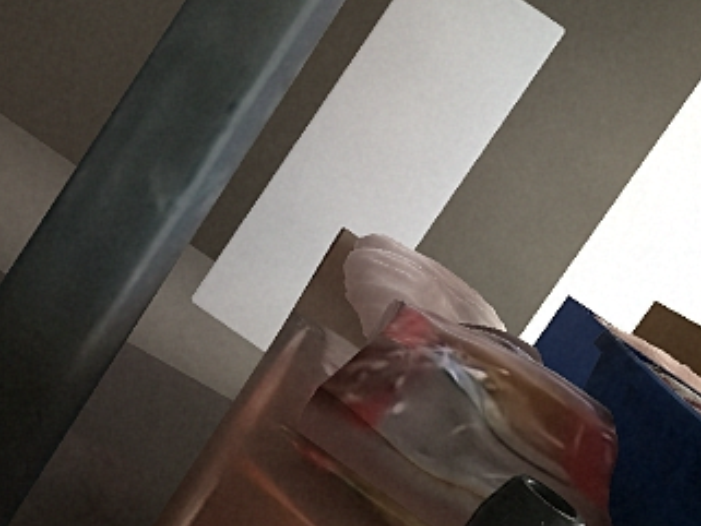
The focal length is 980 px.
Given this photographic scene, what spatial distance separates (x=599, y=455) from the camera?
680 mm

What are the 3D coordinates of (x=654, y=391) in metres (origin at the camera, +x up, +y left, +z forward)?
(-0.101, -0.240, 0.781)

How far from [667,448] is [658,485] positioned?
32 millimetres

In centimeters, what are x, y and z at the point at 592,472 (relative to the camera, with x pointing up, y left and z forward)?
(-14.2, -16.5, 67.5)

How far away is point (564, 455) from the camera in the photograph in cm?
67.5

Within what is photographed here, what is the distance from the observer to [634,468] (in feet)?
2.525

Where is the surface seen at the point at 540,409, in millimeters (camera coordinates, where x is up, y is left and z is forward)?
(-100, -131, 681)

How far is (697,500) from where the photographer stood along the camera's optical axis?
63.2cm

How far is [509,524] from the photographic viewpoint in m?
0.403

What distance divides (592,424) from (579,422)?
14 millimetres

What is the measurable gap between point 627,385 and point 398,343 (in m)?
0.338

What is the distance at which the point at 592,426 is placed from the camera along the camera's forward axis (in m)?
0.690

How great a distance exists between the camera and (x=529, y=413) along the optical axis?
2.218 ft

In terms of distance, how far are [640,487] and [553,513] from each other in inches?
14.43

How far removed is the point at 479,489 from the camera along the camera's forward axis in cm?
59.9

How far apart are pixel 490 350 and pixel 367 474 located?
12.3 centimetres

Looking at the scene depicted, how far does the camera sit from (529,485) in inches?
16.25

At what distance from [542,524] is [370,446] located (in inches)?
9.29
